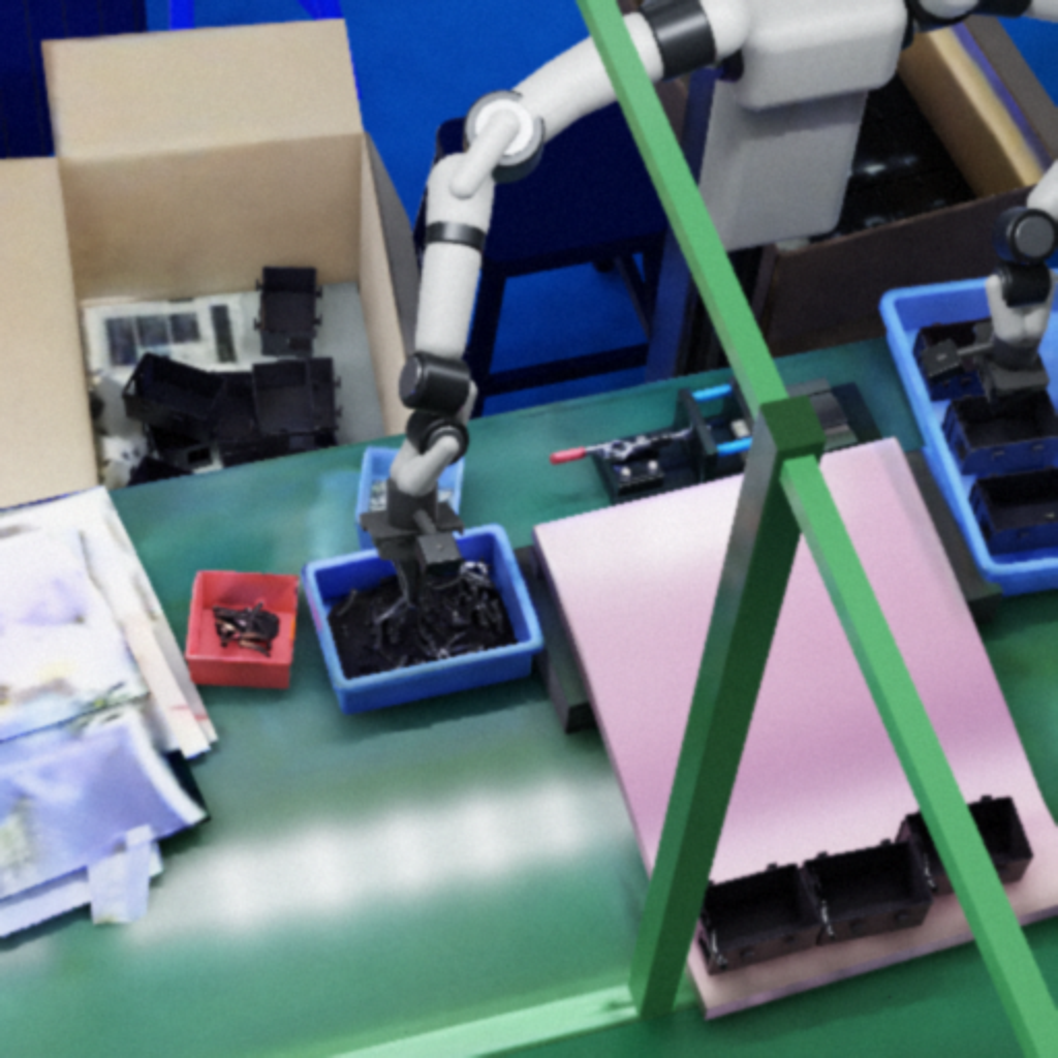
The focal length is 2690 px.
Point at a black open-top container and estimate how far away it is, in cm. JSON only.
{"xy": [854, 899], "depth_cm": 290.8}
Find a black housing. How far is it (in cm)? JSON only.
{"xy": [290, 422], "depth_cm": 371.3}
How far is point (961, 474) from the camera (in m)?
3.27
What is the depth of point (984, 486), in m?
3.21
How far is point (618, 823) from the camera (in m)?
2.98
